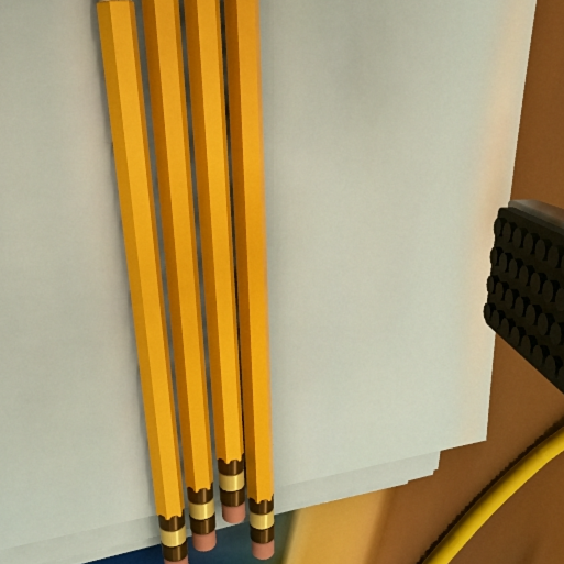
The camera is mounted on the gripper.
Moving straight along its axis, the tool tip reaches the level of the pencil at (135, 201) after 1 inch.
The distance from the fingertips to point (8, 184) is 2 inches.
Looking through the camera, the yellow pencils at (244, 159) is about 6 inches away.
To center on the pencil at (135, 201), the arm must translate left.
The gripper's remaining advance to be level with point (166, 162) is 1 inch.
